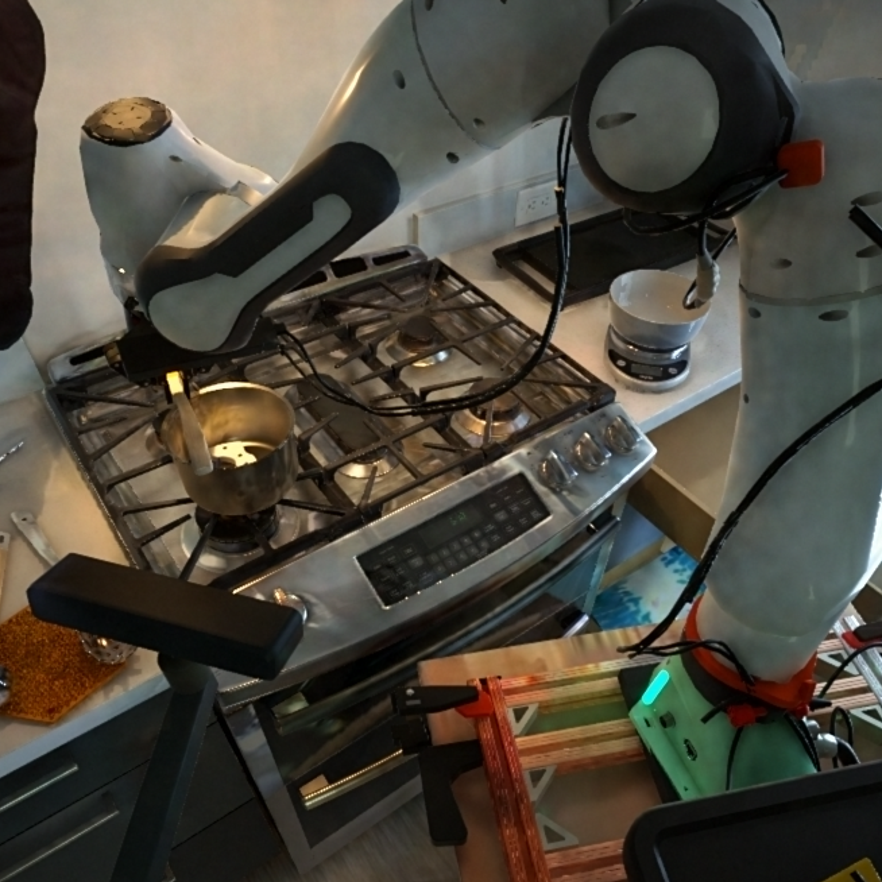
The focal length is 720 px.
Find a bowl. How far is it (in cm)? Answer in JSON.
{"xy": [654, 309], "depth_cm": 135.6}
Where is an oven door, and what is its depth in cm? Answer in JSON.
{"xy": [327, 816], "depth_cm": 139.2}
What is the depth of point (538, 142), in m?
1.543
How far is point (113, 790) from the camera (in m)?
1.012
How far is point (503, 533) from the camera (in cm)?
104.3
